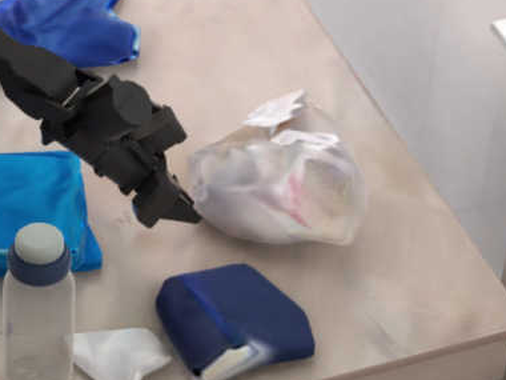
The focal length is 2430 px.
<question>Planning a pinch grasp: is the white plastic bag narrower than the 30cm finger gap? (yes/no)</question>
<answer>Yes.</answer>
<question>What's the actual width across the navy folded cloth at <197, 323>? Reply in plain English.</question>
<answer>The width of the navy folded cloth at <197, 323> is about 16cm.</answer>
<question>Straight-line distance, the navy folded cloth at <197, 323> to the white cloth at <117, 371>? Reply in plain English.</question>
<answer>The estimated distance from the white cloth at <117, 371> to the navy folded cloth at <197, 323> is 12cm.</answer>
